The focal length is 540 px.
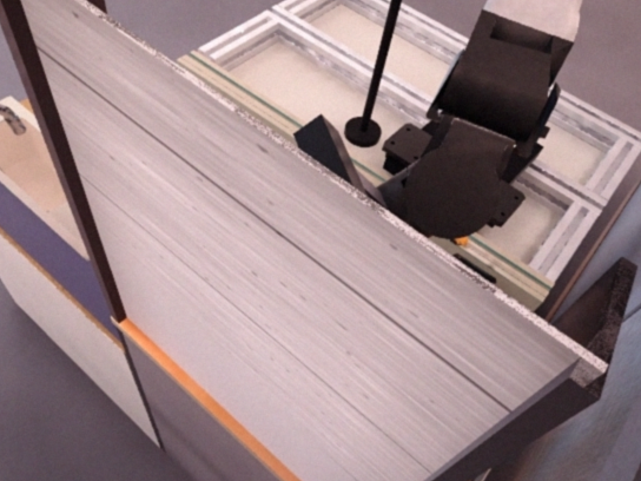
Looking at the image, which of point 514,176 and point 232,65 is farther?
point 232,65

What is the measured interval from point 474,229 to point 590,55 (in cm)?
197.2

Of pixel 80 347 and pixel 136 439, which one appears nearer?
pixel 80 347

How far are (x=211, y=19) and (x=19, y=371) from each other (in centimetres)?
127.0

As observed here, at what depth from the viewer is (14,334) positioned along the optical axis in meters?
1.094

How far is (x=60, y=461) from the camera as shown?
0.967 meters

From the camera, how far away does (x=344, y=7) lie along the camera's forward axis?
3.577 feet

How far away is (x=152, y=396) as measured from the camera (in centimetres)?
71.8

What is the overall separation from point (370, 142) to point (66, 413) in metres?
0.758

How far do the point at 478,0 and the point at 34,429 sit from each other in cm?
203.0

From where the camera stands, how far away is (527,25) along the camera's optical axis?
0.380 metres

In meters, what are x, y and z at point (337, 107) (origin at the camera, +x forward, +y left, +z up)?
(0.912, -0.028, 0.220)

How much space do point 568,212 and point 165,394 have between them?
0.601m

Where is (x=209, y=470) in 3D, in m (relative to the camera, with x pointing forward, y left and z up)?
(0.784, 0.163, -0.338)

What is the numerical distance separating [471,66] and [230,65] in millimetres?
621

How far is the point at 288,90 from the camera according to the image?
3.022 ft

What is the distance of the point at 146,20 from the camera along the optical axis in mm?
1764

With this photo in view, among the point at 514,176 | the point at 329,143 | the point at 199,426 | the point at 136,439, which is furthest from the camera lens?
the point at 136,439

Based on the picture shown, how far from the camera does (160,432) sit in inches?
34.37

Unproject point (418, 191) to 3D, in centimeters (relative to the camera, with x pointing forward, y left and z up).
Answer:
(34.2, -6.1, 3.0)

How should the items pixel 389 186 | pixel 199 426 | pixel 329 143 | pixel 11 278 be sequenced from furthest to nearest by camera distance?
pixel 11 278 → pixel 199 426 → pixel 389 186 → pixel 329 143

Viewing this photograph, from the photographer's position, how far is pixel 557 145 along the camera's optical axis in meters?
0.930

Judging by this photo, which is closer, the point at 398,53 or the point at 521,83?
the point at 521,83
